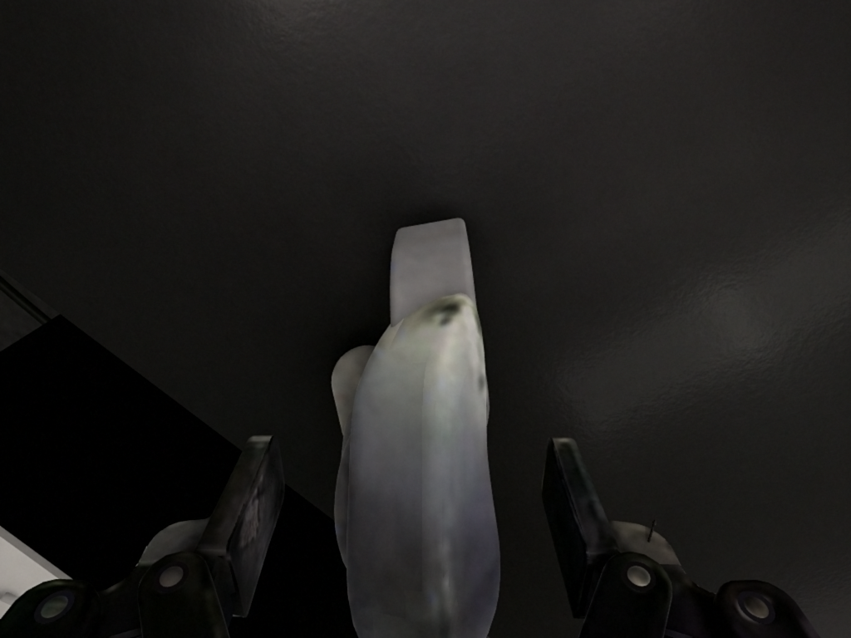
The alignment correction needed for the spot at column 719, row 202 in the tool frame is 12 cm to the right and 5 cm up.
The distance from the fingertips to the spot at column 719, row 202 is 15 cm.
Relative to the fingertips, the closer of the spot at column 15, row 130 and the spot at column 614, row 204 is the spot at column 614, row 204.
